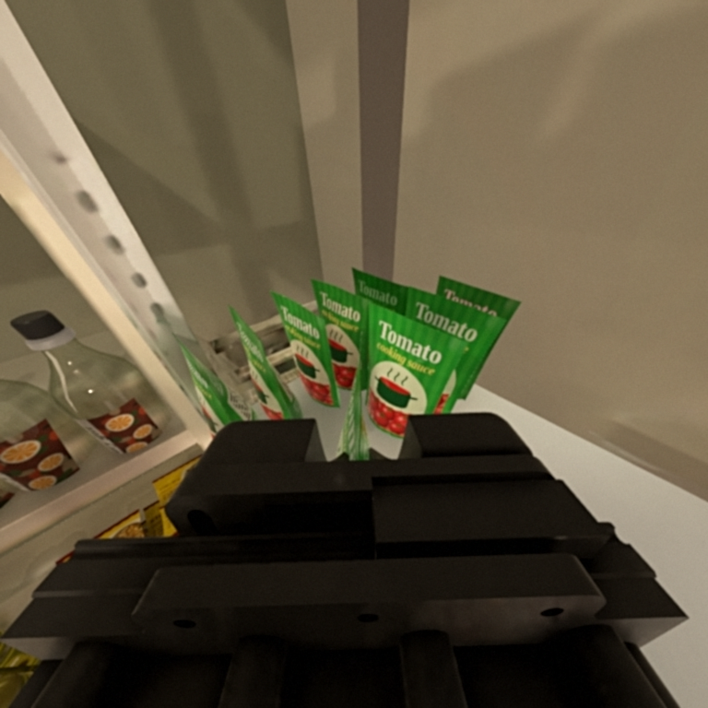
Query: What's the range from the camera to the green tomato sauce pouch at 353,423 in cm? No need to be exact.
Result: roughly 12 centimetres
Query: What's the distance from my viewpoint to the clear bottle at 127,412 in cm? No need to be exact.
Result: roughly 27 centimetres
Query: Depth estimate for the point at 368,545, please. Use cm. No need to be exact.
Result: roughly 3 centimetres
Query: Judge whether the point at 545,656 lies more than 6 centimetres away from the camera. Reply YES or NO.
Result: NO
